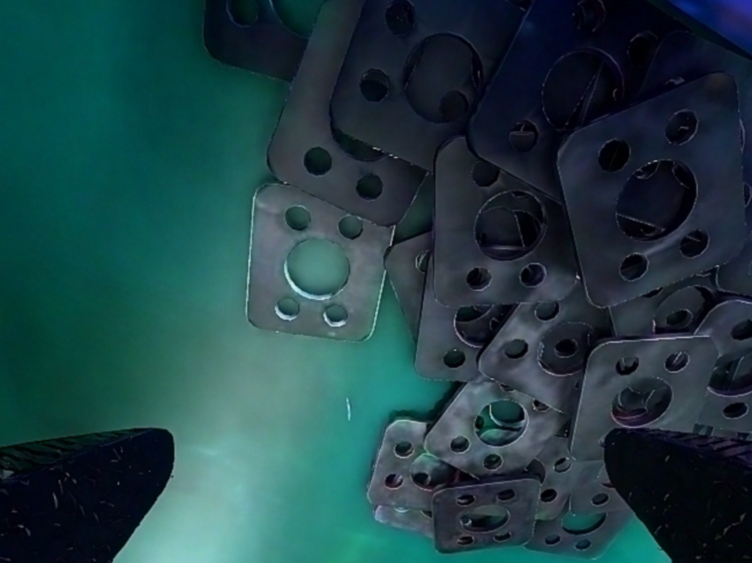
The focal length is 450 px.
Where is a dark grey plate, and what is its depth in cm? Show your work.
Pixel: (516, 513)
Edges: (432, 520), (536, 507)
Size in the image = √((536 − 432)² + (520 − 507)²) = 105 px
Actual size ≈ 5.2 cm
Depth = focal length × actual size / size in the image = 450 × 5.2 / 105 = 22.3 cm
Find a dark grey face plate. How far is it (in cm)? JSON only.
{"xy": [433, 440], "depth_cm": 20.0}
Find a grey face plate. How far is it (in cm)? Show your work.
Pixel: (357, 249)
Edges: (249, 251), (384, 278)
Size in the image = √((384 − 249)² + (278 − 251)²) = 138 px
Actual size ≈ 5.1 cm
Depth = focal length × actual size / size in the image = 450 × 5.1 / 138 = 16.6 cm
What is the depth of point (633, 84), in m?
0.132
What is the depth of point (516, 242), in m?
0.167
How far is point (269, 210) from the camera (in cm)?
16.0
